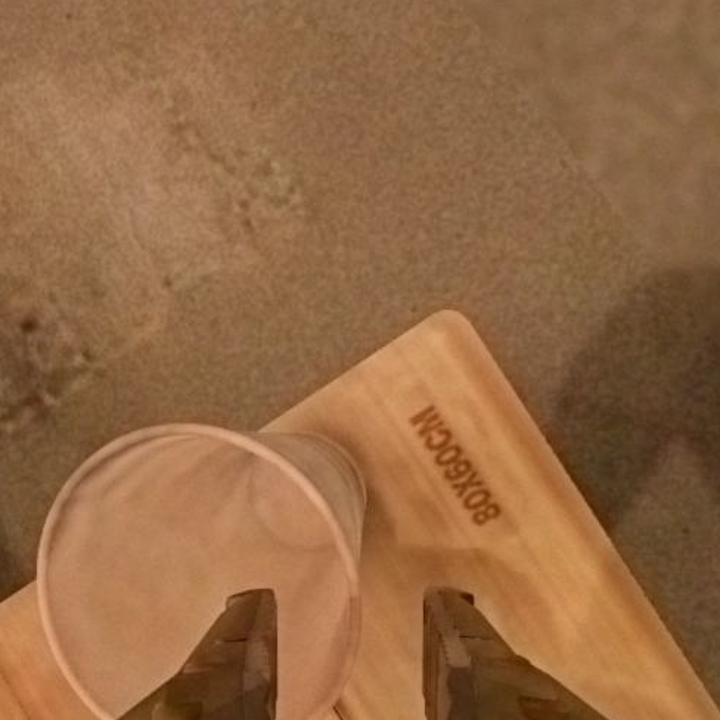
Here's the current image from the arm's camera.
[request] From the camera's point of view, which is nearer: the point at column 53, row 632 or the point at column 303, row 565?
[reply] the point at column 53, row 632
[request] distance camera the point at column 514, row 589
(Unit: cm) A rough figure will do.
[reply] 27 cm
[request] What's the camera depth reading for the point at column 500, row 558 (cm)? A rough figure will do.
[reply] 27 cm
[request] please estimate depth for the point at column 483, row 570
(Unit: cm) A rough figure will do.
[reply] 27 cm
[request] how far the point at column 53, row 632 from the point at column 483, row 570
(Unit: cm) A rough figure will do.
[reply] 17 cm
